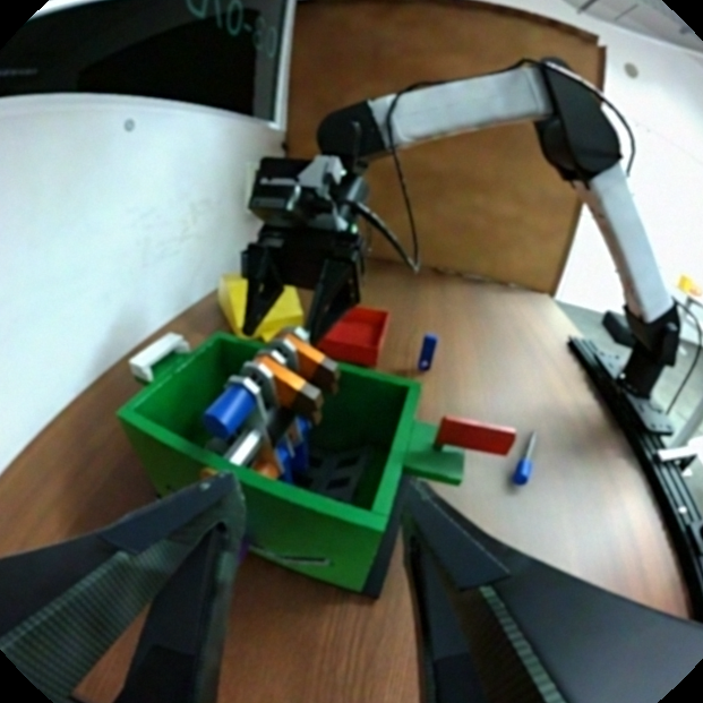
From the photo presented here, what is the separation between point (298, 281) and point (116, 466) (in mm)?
267

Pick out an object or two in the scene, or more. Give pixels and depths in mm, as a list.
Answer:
- green toy machine [275, 516]: 145 mm
- orange bar [301, 391]: 172 mm

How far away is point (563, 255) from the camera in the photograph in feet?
2.372

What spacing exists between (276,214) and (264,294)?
9.9 centimetres

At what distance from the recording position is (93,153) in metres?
0.248

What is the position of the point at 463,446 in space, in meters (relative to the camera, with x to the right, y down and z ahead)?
(0.058, 0.049, 0.154)

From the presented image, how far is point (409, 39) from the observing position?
516 mm

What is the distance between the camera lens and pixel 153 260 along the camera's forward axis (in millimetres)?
424

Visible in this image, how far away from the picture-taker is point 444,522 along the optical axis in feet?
0.136

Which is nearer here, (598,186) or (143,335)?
(598,186)

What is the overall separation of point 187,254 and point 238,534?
1.834 feet

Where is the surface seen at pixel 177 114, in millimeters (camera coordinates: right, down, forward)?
(-280, -377, 360)

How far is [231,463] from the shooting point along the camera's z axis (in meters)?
0.144

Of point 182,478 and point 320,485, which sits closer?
point 182,478

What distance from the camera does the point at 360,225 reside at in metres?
0.848

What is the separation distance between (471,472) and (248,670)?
0.258 meters

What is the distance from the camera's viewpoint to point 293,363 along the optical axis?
196mm

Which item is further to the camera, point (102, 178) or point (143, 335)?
point (143, 335)
